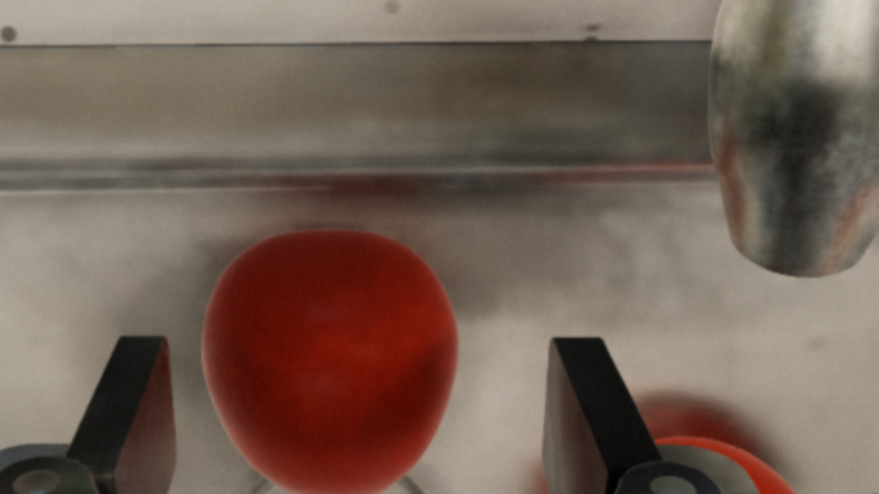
How far is the point at [73, 197] displaced sideways from the gripper fingers in inches? Tell me briefly.
Best guess: 2.0 inches to the left.
Is the point at [449, 242] on the gripper's line, within 1.4 inches?
yes
Estimate the vertical offset, in the gripper frame, from the end-effector axis to the point at [73, 197]. I need it in inches. Tell me briefly.
That's 0.6 inches up, gripper frame.
camera to the point at [73, 197] distance pls
I need it in inches. Tell me briefly.
The point at [73, 197] sits about 8.2 inches away.
